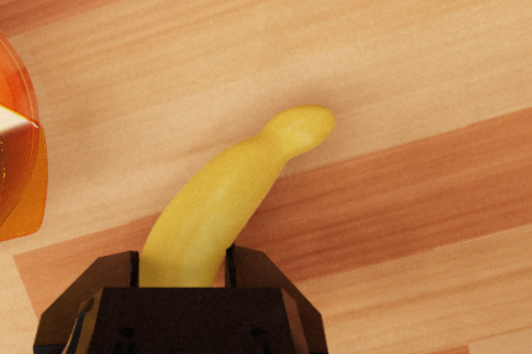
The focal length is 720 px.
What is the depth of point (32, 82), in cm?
19.3
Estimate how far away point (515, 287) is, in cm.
19.3
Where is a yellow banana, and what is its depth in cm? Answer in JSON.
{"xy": [184, 250], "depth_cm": 15.3}
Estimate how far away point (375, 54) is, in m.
0.182
